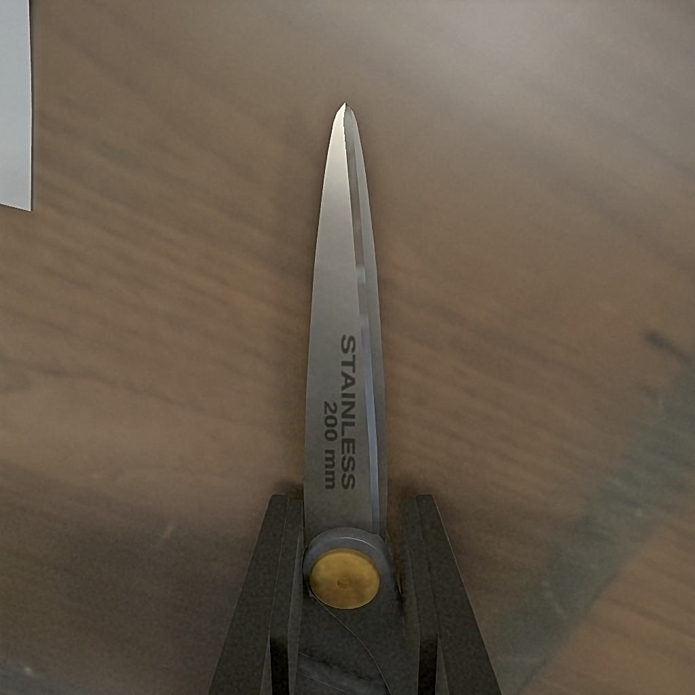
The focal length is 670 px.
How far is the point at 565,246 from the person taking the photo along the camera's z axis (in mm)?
144

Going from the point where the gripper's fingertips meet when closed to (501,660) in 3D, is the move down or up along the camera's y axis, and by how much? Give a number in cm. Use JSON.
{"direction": "down", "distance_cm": 4.1}

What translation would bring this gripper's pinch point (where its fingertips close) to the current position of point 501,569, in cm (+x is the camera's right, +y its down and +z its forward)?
(3.8, 1.3, 1.9)

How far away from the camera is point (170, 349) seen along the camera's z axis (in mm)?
153

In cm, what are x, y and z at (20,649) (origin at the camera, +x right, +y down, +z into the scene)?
(-8.9, 8.2, 18.3)

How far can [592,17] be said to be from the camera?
5.09 inches

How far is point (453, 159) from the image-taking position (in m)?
0.138

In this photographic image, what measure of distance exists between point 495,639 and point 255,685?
0.100m

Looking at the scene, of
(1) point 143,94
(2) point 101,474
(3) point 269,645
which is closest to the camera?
(3) point 269,645

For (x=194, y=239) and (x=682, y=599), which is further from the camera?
(x=682, y=599)

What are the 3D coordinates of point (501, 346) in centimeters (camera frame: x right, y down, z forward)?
(3.5, 0.0, 15.2)

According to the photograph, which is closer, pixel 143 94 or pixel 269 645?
pixel 269 645

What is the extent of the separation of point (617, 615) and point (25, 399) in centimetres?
15.9

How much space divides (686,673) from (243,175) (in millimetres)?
175

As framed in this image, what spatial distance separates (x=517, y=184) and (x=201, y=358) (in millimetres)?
79

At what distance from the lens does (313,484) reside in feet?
0.455

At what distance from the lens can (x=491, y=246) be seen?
0.474 ft

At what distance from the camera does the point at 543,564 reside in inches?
6.80

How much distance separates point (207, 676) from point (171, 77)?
15.4 cm

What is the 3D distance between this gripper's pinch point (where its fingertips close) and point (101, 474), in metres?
0.063

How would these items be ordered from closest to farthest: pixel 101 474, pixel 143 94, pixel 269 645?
pixel 269 645 → pixel 143 94 → pixel 101 474

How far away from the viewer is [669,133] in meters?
0.136

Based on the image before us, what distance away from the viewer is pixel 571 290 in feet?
0.485

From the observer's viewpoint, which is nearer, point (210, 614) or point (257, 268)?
point (257, 268)

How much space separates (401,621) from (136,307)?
9.0 cm

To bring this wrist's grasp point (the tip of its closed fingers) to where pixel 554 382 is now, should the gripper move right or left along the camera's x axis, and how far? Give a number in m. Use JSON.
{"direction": "right", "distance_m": 0.047}

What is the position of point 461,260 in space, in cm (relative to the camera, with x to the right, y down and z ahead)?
(2.5, -1.9, 14.6)
